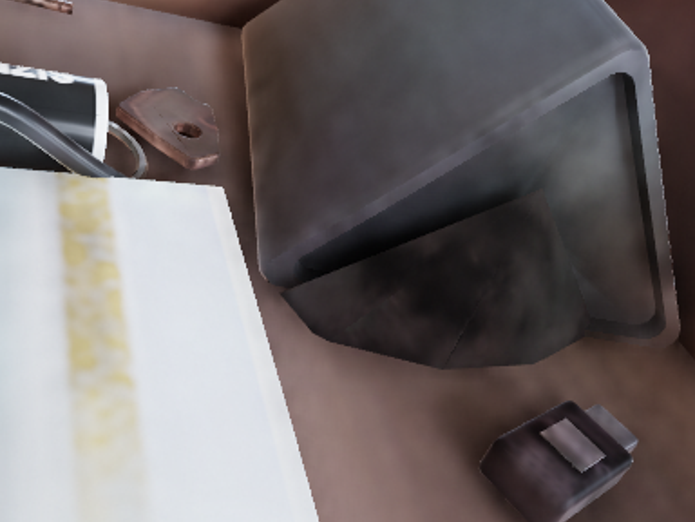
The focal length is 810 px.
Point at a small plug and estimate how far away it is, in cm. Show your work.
Position in the image: (525, 464)
Edge pixels: (532, 419), (592, 500)
Span in pixels = √((592 - 532)² + (500 - 419)²) = 101 px
Physical span ≈ 1.1 cm
Distance = focal length × physical span / span in pixels = 810 × 1.1 / 101 = 8.8 cm
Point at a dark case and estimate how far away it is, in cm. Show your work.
Position in the image: (447, 182)
Edge pixels: (250, 147), (653, 101)
Span in pixels = √((653 - 250)² + (147 - 101)²) = 406 px
Physical span ≈ 6.1 cm
Distance = focal length × physical span / span in pixels = 810 × 6.1 / 406 = 12.2 cm
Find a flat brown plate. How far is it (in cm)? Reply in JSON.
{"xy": [176, 111], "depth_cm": 13.2}
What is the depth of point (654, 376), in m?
0.127
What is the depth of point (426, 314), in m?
0.109
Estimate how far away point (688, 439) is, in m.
0.117
